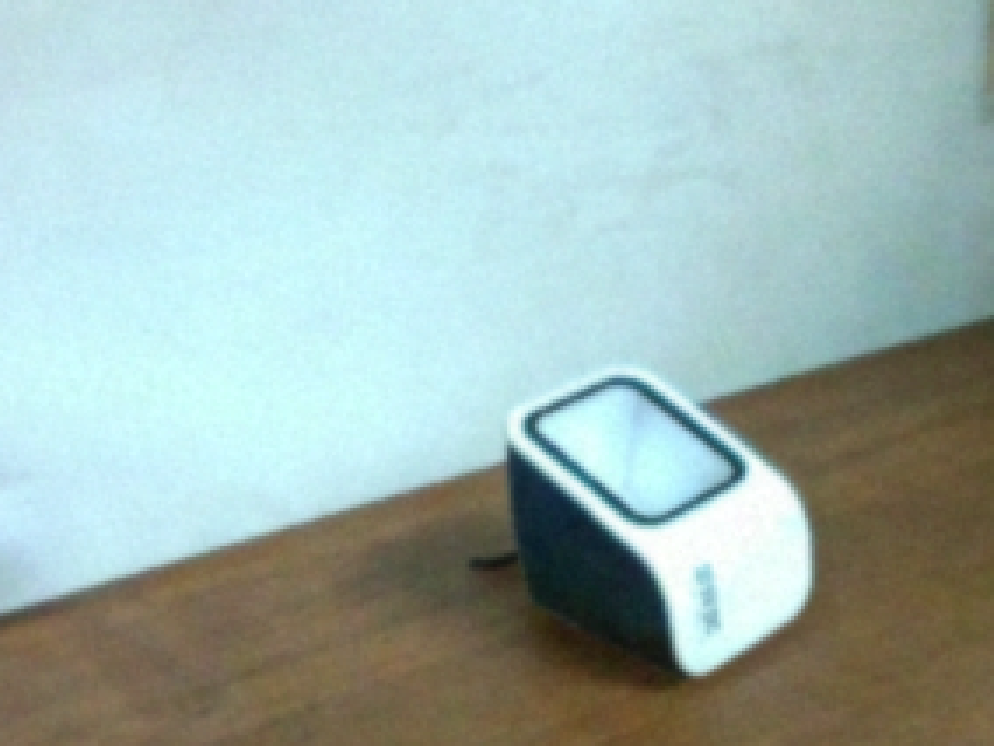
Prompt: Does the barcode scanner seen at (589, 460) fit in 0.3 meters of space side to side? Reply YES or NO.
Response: YES.

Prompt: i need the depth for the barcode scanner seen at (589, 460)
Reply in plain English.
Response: In camera coordinates, the barcode scanner seen at (589, 460) has a depth of 0.773 meters.

